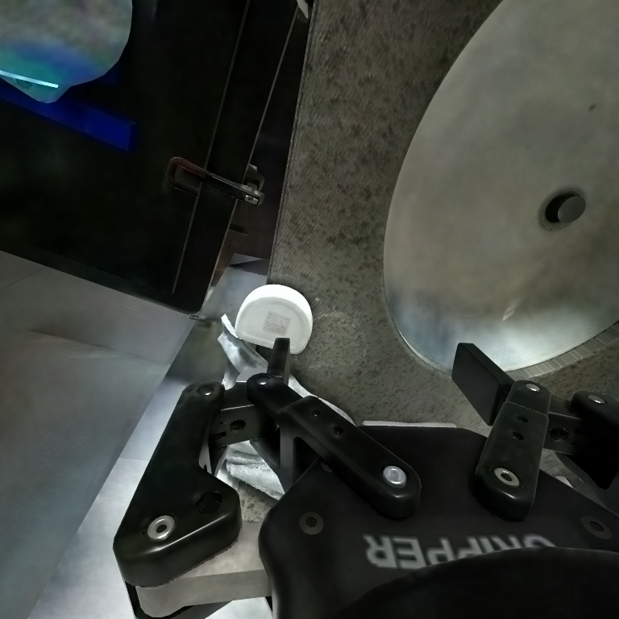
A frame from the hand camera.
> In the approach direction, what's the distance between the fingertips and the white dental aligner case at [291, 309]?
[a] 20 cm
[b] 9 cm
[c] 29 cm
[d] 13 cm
[d]
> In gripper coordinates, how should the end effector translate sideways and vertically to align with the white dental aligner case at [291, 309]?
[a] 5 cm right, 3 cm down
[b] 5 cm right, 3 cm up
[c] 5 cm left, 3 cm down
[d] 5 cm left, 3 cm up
[c]
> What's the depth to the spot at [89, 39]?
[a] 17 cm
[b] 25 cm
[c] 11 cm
[b]
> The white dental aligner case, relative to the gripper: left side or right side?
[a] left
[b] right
[a]
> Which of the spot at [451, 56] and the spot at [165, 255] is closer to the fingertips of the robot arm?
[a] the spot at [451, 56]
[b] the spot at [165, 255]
[a]
